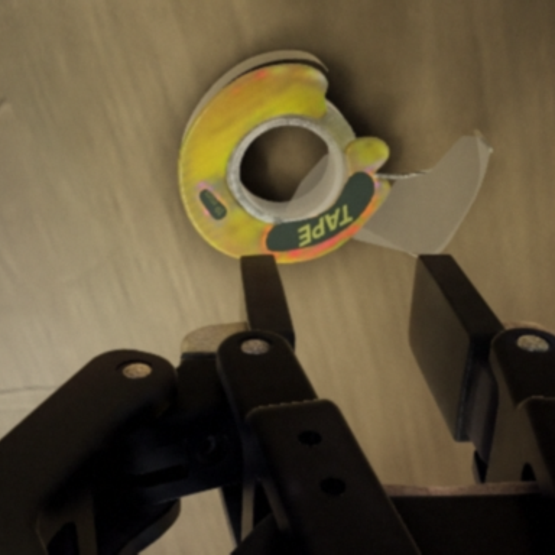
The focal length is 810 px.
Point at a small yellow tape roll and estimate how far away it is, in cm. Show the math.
Location: (422, 207)
Edge pixels: (190, 118), (452, 237)
Size in pixels = sqrt((452 - 190)^2 + (237 - 118)^2) = 288 px
Real size: about 7.6 cm
Distance from the camera = focal length * real size / size in pixels = 810 * 7.6 / 288 = 21.4 cm
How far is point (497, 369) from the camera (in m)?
0.12
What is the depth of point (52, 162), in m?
0.22
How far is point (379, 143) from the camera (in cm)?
20.4
